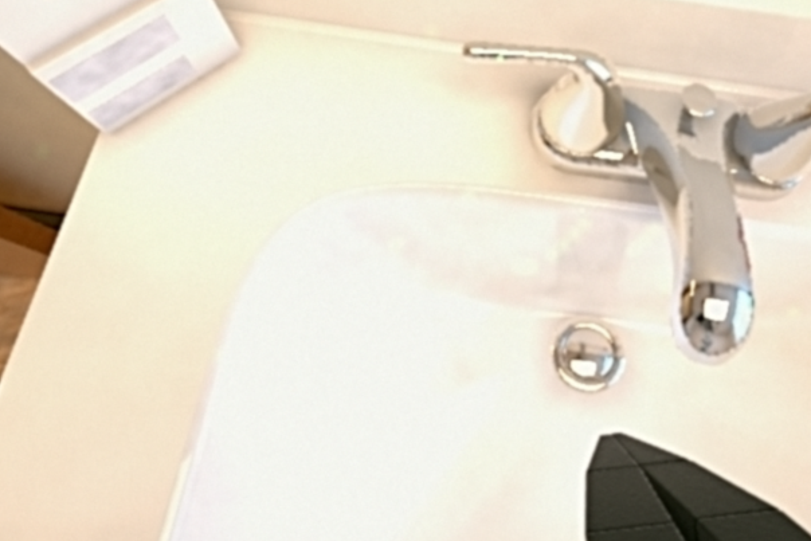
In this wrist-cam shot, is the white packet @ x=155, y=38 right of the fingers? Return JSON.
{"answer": false}
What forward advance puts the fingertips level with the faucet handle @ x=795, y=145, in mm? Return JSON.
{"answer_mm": 116}
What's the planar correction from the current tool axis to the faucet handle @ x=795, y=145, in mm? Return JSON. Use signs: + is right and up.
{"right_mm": 123, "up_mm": 91}
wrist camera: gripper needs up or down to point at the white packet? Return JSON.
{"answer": "up"}
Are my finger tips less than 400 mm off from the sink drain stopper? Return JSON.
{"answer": true}
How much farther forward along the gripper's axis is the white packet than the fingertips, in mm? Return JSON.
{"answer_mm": 135}
